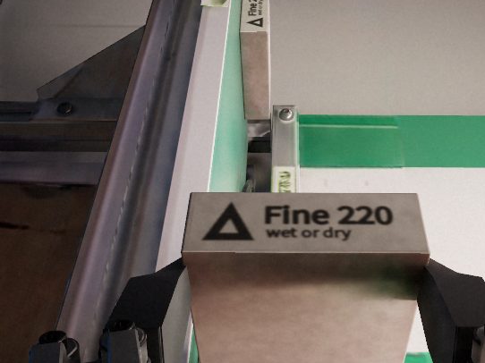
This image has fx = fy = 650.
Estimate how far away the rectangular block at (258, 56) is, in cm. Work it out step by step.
Actual span ≈ 2.5 cm
Endpoints: (240, 56), (270, 56)
Apparent span = 270 − 240 = 30 px
Depth = focal length × actual span / apparent span = 650 × 2.5 / 30 = 54.2 cm
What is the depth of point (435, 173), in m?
0.64
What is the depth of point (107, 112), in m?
0.68
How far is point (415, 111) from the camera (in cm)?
81.9
